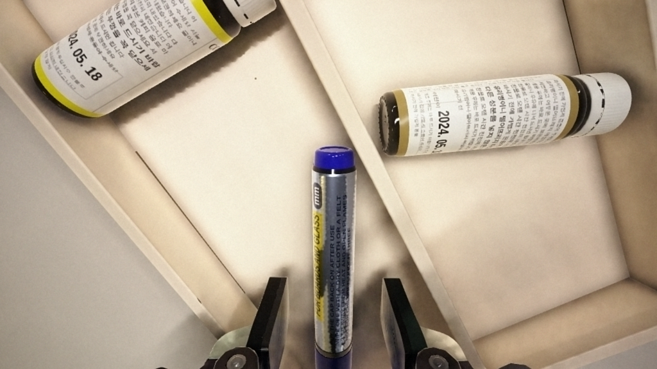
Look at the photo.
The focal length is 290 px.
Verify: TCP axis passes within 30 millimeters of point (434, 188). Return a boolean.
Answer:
False
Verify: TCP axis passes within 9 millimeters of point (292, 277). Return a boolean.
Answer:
False
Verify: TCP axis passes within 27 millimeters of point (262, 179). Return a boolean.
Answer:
False
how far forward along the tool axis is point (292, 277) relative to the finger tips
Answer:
13 millimeters
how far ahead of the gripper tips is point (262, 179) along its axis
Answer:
12 millimeters
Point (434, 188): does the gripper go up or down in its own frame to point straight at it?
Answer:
Up
